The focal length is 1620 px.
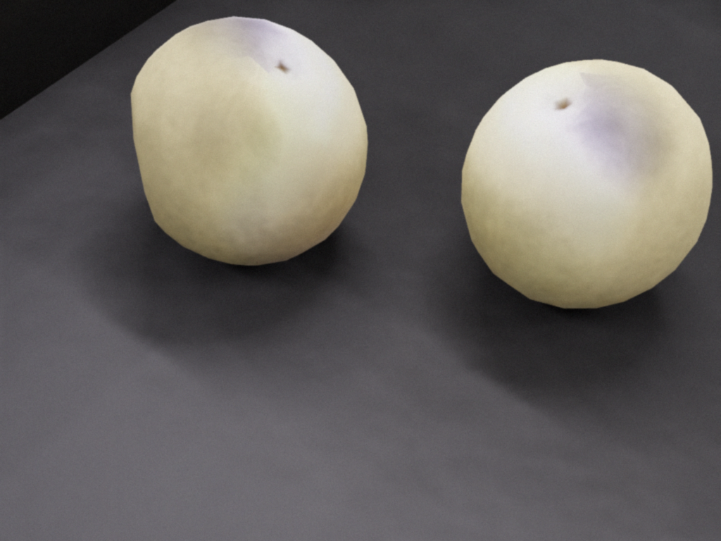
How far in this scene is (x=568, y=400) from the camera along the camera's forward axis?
544 millimetres

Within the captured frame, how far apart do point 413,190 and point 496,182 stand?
0.086 metres

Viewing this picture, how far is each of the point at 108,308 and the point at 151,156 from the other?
0.205 feet

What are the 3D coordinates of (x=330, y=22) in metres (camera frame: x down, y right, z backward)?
(-0.104, -0.013, -0.680)

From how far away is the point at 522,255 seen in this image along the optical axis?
20.90 inches

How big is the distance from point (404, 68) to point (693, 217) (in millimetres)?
174

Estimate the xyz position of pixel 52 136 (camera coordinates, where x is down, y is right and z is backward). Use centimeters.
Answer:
(-5.2, -11.9, -62.4)

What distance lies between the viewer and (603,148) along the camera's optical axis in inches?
20.18

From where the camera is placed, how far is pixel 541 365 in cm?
55.4

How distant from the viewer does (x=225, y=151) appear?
0.521 m

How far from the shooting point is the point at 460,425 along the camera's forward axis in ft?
1.753

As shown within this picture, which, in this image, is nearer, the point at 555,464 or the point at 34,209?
the point at 555,464

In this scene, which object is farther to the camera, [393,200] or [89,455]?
[393,200]

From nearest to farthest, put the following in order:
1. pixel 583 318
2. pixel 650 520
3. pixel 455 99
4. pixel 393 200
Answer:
pixel 650 520 → pixel 583 318 → pixel 393 200 → pixel 455 99

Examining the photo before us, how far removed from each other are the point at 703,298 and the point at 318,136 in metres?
0.155

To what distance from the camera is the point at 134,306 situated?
22.25 inches

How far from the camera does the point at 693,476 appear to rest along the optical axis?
0.524 m
